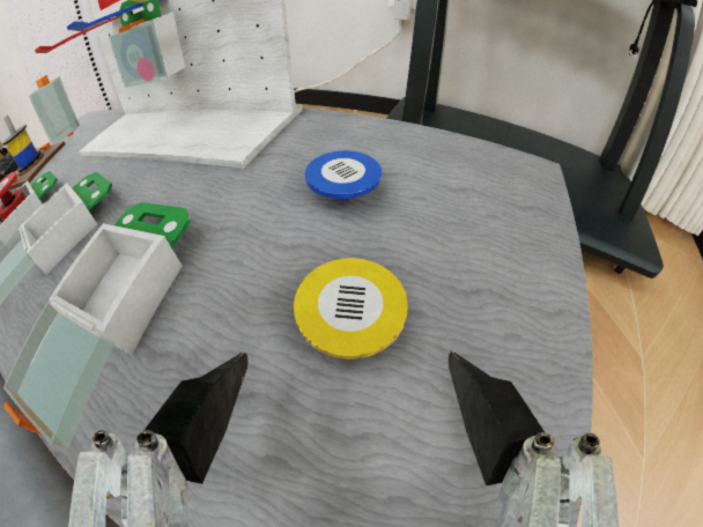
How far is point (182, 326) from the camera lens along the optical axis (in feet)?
0.591

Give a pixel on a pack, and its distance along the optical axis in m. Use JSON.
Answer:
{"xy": [141, 46], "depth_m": 0.237}

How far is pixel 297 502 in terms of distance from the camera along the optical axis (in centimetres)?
12.0

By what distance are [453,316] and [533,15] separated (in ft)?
2.787

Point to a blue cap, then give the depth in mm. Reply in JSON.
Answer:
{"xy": [362, 172], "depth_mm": 235}

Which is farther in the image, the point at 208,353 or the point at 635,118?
the point at 635,118

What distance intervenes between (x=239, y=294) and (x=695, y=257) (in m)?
1.186

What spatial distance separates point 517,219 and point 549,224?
0.033m

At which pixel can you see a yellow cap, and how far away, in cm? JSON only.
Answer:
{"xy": [343, 296], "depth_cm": 16.6}

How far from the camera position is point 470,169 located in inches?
11.11

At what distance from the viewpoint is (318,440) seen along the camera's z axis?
14.0 centimetres

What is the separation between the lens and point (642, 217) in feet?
1.669

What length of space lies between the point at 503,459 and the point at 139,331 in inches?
8.18

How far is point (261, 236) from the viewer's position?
0.228 metres

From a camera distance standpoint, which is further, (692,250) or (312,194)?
(692,250)

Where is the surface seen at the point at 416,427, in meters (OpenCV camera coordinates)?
(0.033, 0.083, 0.144)

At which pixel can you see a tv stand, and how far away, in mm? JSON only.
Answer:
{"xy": [605, 184], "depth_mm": 580}

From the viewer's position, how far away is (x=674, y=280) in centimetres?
50.5

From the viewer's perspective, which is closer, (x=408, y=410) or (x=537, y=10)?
(x=408, y=410)

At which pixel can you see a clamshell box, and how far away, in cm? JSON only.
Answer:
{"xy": [44, 383], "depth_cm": 12.5}

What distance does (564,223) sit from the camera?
0.777ft

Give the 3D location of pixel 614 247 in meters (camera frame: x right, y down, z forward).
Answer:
(0.499, -0.030, 0.453)
